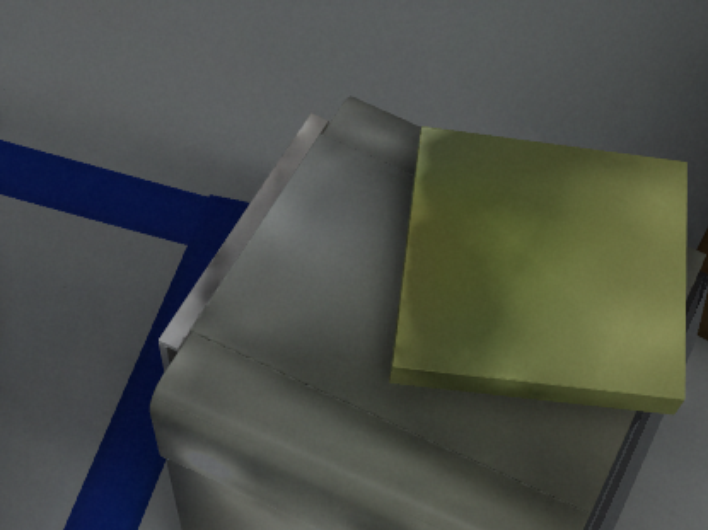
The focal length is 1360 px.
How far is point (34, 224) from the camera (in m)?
0.51
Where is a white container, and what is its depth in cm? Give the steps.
Pixel: (452, 483)
Edges: (188, 296), (626, 499)
Span in pixels = √((626 - 188)² + (499 - 296)²) = 483 px
True span ≈ 12.7 cm
Depth = focal length × true span / span in pixels = 1360 × 12.7 / 483 = 35.8 cm
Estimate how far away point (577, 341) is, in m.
0.35
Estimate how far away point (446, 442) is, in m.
0.35
